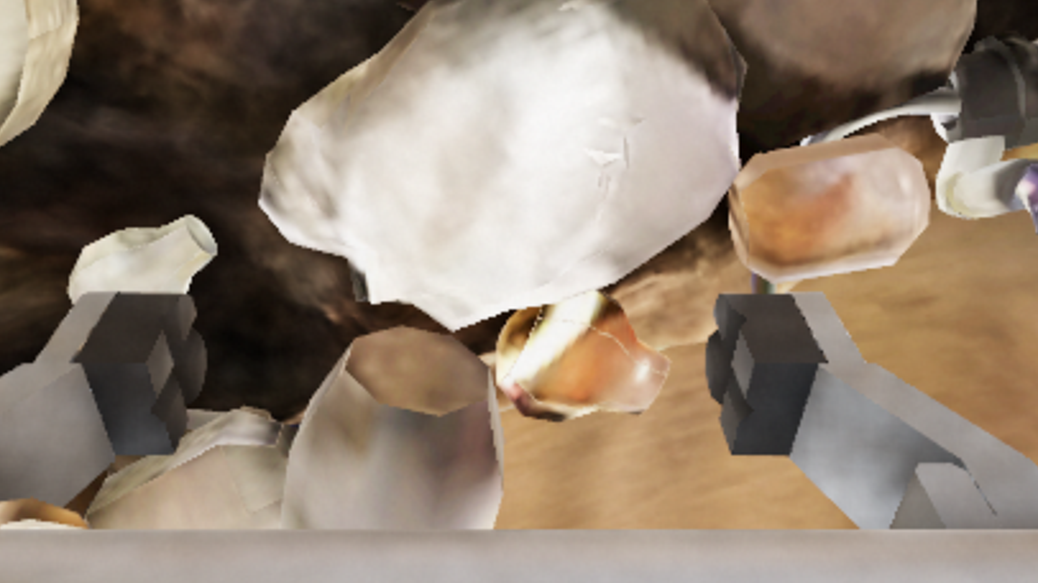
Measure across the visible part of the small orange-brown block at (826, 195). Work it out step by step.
Actual size ≈ 3.4 cm
Endpoints: (818, 143), (840, 273)
Size in pixels = sqrt((840 - 818)^2 + (273 - 143)^2) = 132 px
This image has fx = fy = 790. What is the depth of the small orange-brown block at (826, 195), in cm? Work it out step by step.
Distance from the camera = focal length * actual size / size in pixels = 790 * 3.4 / 132 = 20.3 cm
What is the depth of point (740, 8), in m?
0.15
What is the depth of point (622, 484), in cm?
19.3
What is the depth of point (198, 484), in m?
0.11
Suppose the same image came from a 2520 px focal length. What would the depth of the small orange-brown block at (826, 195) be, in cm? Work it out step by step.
Distance from the camera = focal length * actual size / size in pixels = 2520 * 3.4 / 132 = 64.9 cm
